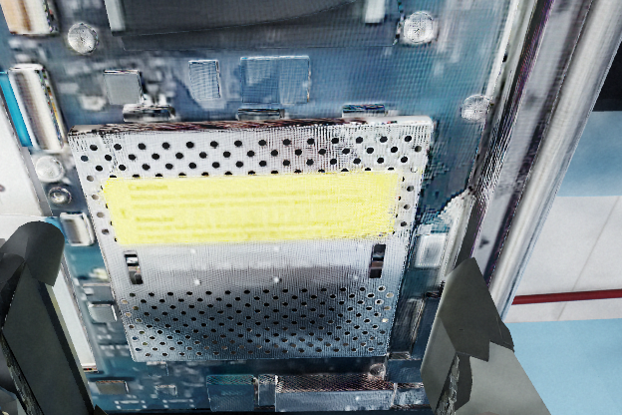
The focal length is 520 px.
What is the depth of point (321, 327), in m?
0.16
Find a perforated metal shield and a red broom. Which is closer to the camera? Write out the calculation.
Perforated metal shield: pixel (278, 240), depth ~ 12.9 cm
Red broom: pixel (593, 293), depth ~ 123.4 cm
Comparison: 12.9 < 123.4
Closer: perforated metal shield
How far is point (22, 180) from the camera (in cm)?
12.8
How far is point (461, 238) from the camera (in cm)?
14.3
